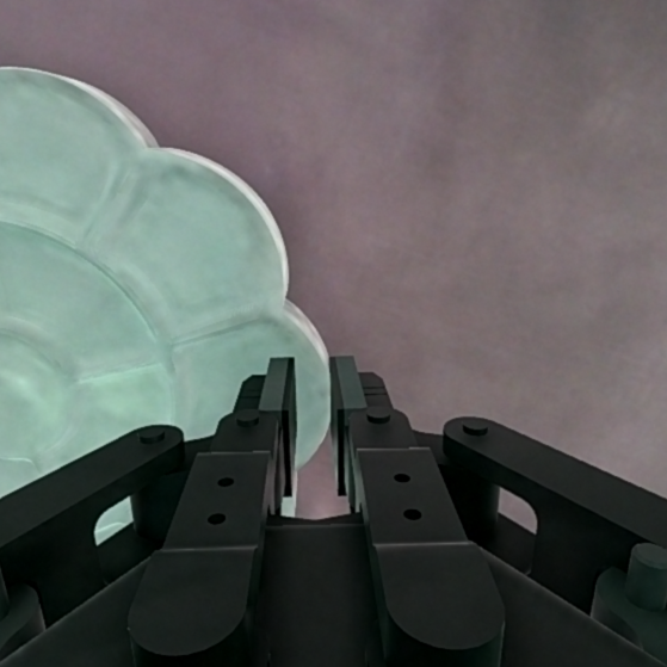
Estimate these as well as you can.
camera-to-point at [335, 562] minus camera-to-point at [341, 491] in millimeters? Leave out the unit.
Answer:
-52
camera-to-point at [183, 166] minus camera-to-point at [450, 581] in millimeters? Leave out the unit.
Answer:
74
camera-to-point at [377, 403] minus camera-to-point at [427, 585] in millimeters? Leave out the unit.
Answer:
73
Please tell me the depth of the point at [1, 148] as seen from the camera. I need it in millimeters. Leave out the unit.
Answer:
138
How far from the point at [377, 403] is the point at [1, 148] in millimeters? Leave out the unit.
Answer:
112
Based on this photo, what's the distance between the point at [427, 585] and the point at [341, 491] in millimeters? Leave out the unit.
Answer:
69
